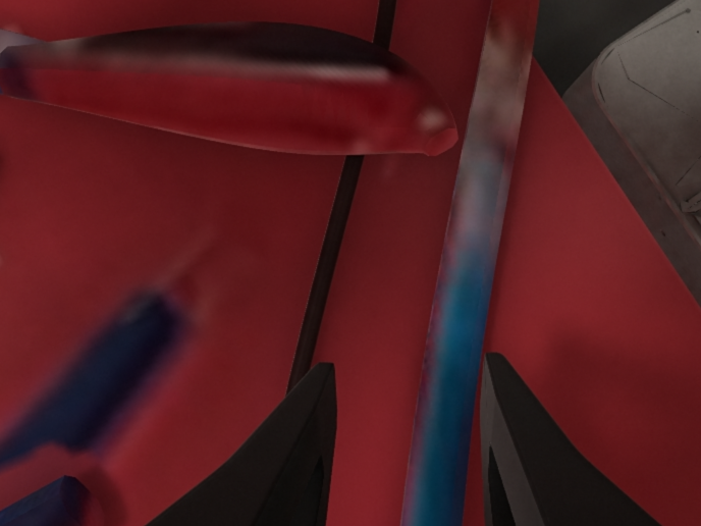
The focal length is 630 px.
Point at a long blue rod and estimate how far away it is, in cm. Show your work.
Pixel: (448, 396)
Opposite edges: (444, 239), (498, 247)
Span in the image = √((498 - 444)² + (247 - 239)²) = 55 px
Real span ≈ 1.3 cm
Distance = focal length · real span / span in the image = 630 · 1.3 / 55 = 14.9 cm
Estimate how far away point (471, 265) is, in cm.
14.5
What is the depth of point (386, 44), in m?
0.154
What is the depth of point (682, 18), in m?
0.666
